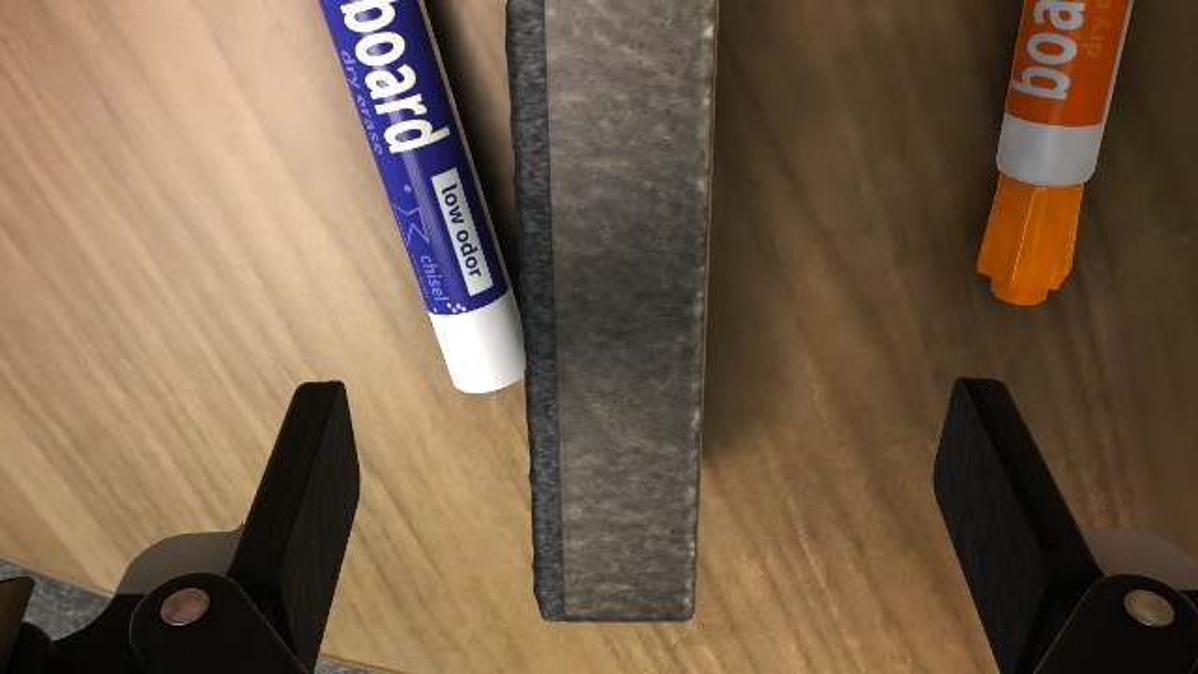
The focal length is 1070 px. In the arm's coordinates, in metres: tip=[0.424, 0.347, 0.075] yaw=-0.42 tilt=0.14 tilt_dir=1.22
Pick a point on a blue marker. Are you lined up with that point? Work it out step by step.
Blue marker: at (431, 225)
Going straight down, the gripper lands at: (643, 353)
Offset right in the image ≈ -0.039 m
Offset up in the image ≈ 0.009 m
Image right, in the arm's axes = (cos(yaw), sin(yaw)) = (cos(-0.42), sin(-0.42)) = (0.913, -0.408)
Image up, in the arm's axes = (-sin(yaw), cos(yaw)) = (0.408, 0.913)
Move = offset right * image right + offset up * image up = -0.039 * (0.913, -0.408) + 0.009 * (0.408, 0.913) = (-0.032, 0.024) m
Goal = tip + move = (0.424, 0.347) + (-0.032, 0.024) = (0.392, 0.371) m
Distance to move = sqrt((-0.032)^2 + 0.024^2) = 0.040 m
Lined up (within 0.02 m)? 0.040 >= 0.02, so no
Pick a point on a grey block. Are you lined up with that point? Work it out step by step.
Grey block: at (605, 133)
Going straight down, the gripper lands at: (643, 353)
Offset right in the image ≈ -0.006 m
Offset up in the image ≈ 0.037 m
Image right, in the arm's axes = (cos(yaw), sin(yaw)) = (cos(-0.42), sin(-0.42)) = (0.913, -0.408)
Image up, in the arm's axes = (-sin(yaw), cos(yaw)) = (0.408, 0.913)
Move = offset right * image right + offset up * image up = -0.006 * (0.913, -0.408) + 0.037 * (0.408, 0.913) = (0.010, 0.036) m
Goal = tip + move = (0.424, 0.347) + (0.010, 0.036) = (0.434, 0.383) m
Distance to move = sqrt(0.010^2 + 0.036^2) = 0.037 m
Lined up (within 0.02 m)? 0.037 >= 0.02, so no
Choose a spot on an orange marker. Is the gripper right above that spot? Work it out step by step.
Orange marker: at (1051, 90)
Going straight down, the gripper lands at: (643, 353)
Offset right in the image ≈ 0.071 m
Offset up in the image ≈ 0.034 m
Image right, in the arm's axes = (cos(yaw), sin(yaw)) = (cos(-0.42), sin(-0.42)) = (0.913, -0.408)
Image up, in the arm's axes = (-sin(yaw), cos(yaw)) = (0.408, 0.913)
Move = offset right * image right + offset up * image up = 0.071 * (0.913, -0.408) + 0.034 * (0.408, 0.913) = (0.079, 0.002) m
Goal = tip + move = (0.424, 0.347) + (0.079, 0.002) = (0.503, 0.349) m
Distance to move = sqrt(0.079^2 + 0.002^2) = 0.079 m
Lined up (within 0.02 m)? 0.079 >= 0.02, so no
